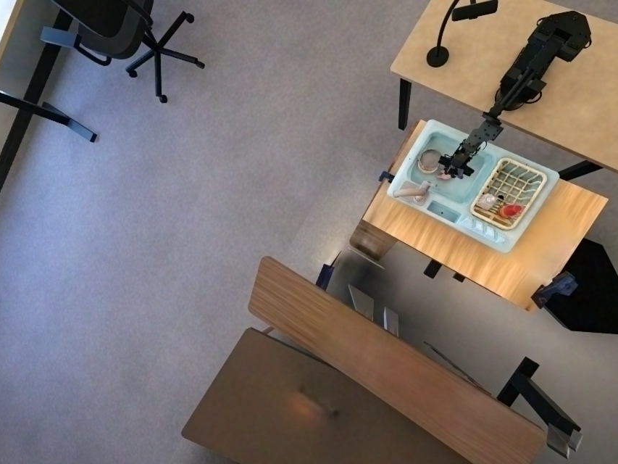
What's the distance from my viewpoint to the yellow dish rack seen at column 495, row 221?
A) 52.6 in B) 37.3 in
B

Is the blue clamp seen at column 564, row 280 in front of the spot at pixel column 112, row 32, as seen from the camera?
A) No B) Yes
B

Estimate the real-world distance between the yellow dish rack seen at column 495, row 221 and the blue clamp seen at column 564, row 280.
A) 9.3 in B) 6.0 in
A

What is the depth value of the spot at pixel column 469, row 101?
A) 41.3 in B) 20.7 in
A

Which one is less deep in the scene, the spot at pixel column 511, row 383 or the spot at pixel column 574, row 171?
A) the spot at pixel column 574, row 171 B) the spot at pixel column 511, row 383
A

